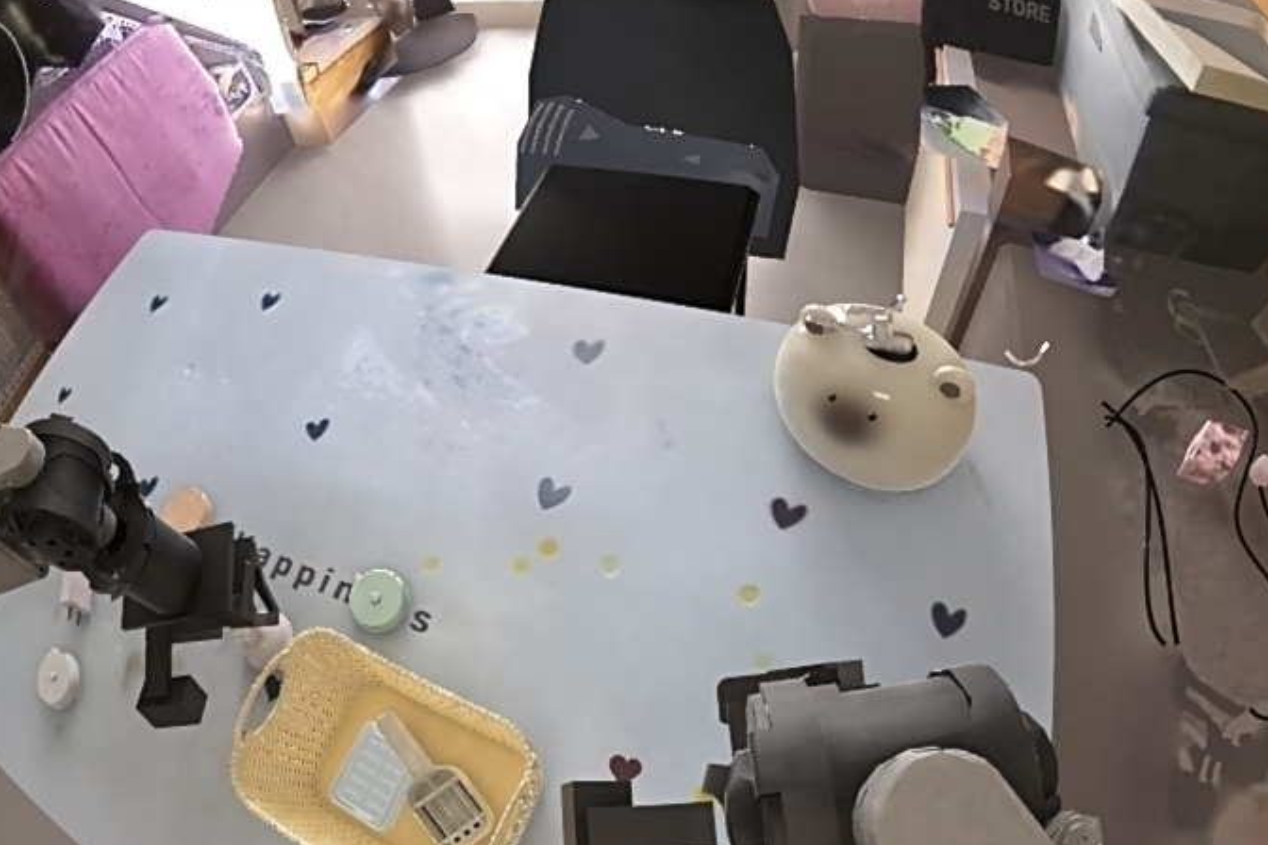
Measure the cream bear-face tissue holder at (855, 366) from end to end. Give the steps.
True size ≈ 16.9 cm
Endpoints: (801, 315), (946, 471)
Size in pixels = sqrt((946 - 801)^2 + (471 - 315)^2) = 213 px
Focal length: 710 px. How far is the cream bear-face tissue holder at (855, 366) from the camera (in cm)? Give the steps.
Distance = focal length * true size / size in pixels = 710 * 16.9 / 213 = 56.3 cm
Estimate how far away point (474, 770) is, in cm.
43.3
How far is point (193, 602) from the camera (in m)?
0.361
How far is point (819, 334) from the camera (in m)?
0.538
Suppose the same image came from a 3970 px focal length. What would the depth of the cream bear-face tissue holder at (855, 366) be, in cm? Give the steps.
Distance = focal length * true size / size in pixels = 3970 * 16.9 / 213 = 315.0 cm
